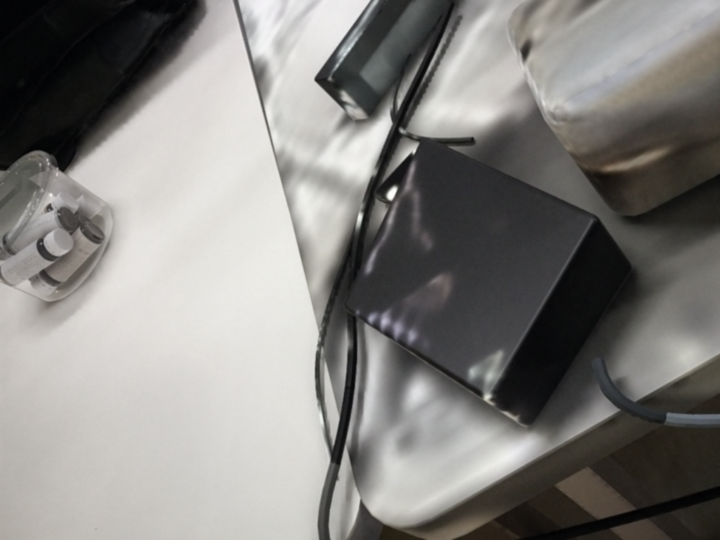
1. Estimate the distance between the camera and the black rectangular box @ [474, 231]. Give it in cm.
33.6 centimetres
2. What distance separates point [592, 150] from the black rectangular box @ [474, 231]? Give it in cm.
6.5 centimetres
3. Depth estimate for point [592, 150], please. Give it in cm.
29.8 centimetres
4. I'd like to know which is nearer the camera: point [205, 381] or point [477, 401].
point [477, 401]
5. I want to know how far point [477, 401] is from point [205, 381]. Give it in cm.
20.8 centimetres
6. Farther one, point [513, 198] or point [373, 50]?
point [373, 50]
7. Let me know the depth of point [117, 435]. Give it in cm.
51.1 centimetres
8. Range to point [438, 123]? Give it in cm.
45.3 centimetres
